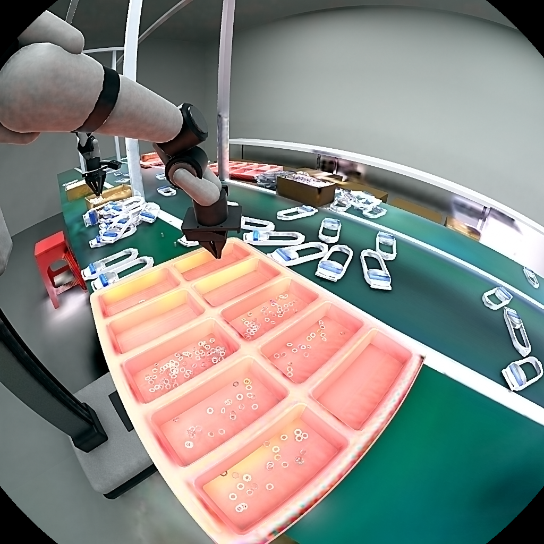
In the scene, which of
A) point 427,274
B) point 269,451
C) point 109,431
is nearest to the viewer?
point 269,451

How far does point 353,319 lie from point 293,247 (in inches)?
9.85

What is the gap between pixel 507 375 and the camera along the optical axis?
238 millimetres

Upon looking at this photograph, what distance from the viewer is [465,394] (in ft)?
0.79

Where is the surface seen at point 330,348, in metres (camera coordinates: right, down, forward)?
(0.084, 0.109, 0.322)

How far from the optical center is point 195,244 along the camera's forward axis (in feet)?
1.82

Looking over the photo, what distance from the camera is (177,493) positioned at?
0.452 feet

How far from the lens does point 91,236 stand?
1.978ft

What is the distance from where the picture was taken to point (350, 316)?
13.66 inches

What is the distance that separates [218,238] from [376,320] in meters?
0.29

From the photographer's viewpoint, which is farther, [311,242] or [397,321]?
[311,242]

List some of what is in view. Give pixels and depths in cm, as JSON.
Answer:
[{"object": "buckle", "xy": [333, 272], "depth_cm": 46.8}, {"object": "grey metal post", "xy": [128, 54], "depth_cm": 47.6}, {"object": "red plastic stool", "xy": [47, 253], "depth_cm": 118.7}, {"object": "pink tray", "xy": [260, 379], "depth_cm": 27.4}]

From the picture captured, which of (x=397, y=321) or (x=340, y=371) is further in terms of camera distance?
(x=397, y=321)

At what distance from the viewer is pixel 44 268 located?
47.14 inches

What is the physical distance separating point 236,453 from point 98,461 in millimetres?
857

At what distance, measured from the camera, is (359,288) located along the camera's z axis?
1.471ft

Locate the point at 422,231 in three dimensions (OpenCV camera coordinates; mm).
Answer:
(536, -145, 724)

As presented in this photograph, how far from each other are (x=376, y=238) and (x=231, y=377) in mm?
532
